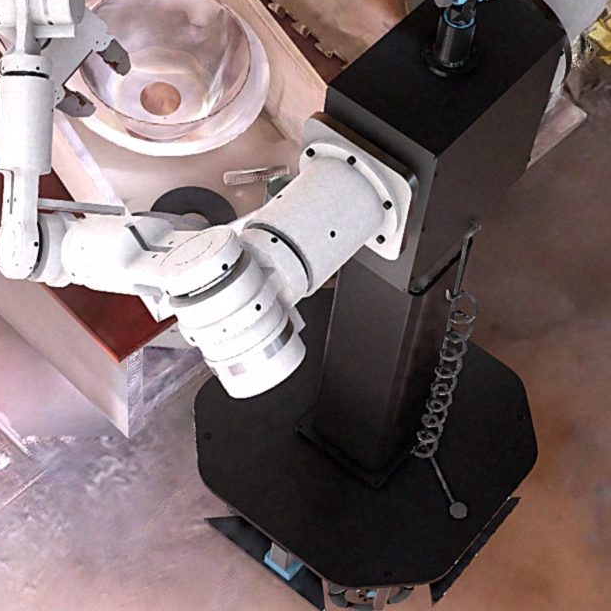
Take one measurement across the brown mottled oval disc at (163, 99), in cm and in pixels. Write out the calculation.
True span ≈ 7.0 cm
Edge pixels: (140, 99), (181, 99)
Span in pixels = 181 - 140 = 41 px
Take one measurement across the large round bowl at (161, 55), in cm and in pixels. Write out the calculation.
True span ≈ 26.0 cm
Edge pixels: (108, 108), (217, 0)
Span in pixels = √((217 - 108)² + (108 - 0)²) = 153 px
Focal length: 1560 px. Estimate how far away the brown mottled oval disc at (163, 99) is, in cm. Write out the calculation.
Depth = focal length · true span / span in pixels = 1560 · 7.0 / 41 = 266.3 cm
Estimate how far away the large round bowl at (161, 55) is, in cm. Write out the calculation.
Depth = focal length · true span / span in pixels = 1560 · 26.0 / 153 = 265.1 cm
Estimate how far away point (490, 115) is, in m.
1.897
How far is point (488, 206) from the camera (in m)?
2.132
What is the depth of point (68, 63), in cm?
228.6
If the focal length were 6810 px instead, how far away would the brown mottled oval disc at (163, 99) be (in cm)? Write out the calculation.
Depth = focal length · true span / span in pixels = 6810 · 7.0 / 41 = 1162.7 cm
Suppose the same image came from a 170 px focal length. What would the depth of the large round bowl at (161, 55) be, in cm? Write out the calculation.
Depth = focal length · true span / span in pixels = 170 · 26.0 / 153 = 28.9 cm
